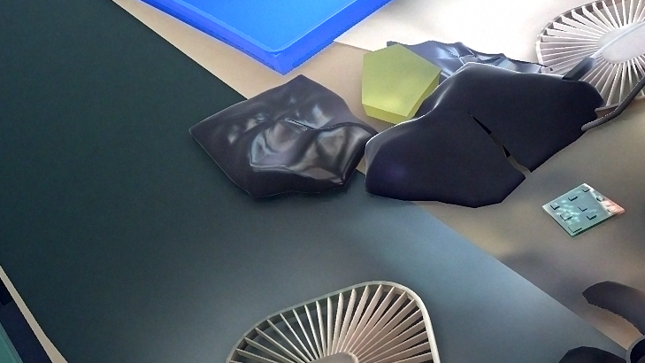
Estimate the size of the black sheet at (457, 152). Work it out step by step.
Real span ≈ 16.4 cm
Opposite edges: (398, 200), (557, 74)
Span in pixels = √((557 - 398)² + (200 - 74)²) = 203 px
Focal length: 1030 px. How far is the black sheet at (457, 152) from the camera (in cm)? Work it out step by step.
Depth = focal length × real span / span in pixels = 1030 × 16.4 / 203 = 83.2 cm
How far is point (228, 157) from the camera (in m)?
0.924
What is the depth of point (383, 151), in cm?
84.0
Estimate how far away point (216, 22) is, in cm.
110.4
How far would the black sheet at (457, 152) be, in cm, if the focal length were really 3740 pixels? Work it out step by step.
Depth = focal length × real span / span in pixels = 3740 × 16.4 / 203 = 302.1 cm
